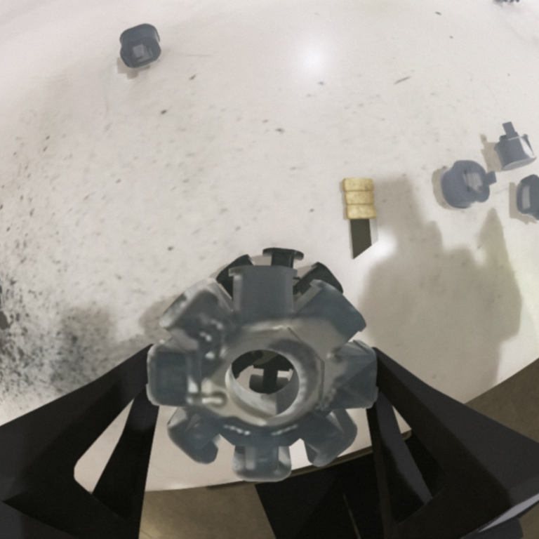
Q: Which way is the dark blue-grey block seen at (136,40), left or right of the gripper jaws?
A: left
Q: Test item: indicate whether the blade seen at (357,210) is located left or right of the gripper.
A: right
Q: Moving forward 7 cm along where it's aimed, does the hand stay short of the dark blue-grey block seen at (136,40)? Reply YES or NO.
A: YES
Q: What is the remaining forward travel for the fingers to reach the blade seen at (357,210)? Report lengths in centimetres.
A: 10 cm
